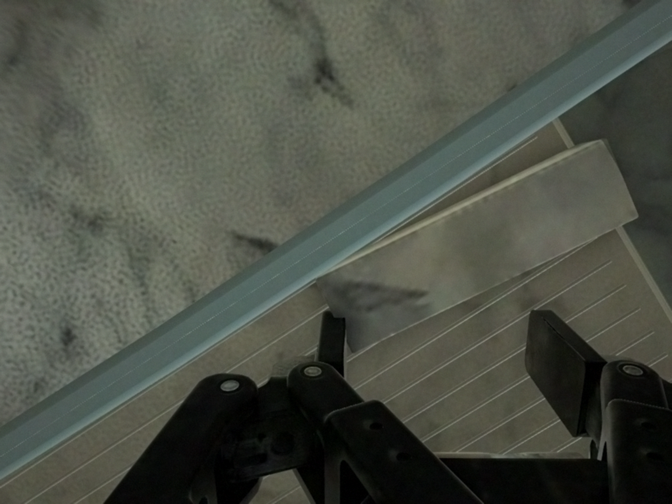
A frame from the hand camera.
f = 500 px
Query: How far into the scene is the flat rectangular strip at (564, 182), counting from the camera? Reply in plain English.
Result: The range from the camera to the flat rectangular strip at (564, 182) is 148 mm.
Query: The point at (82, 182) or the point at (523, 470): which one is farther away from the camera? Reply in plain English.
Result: Between the point at (523, 470) and the point at (82, 182), the one that lies farther from the camera is the point at (82, 182).
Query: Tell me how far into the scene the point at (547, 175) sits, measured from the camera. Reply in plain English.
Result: The distance from the camera to the point at (547, 175) is 148 mm.
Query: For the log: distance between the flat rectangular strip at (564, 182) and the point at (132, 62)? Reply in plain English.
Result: The distance of the flat rectangular strip at (564, 182) from the point at (132, 62) is about 141 mm.
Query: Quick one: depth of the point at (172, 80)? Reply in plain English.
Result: Seen from the camera, the point at (172, 80) lies at a depth of 164 mm.
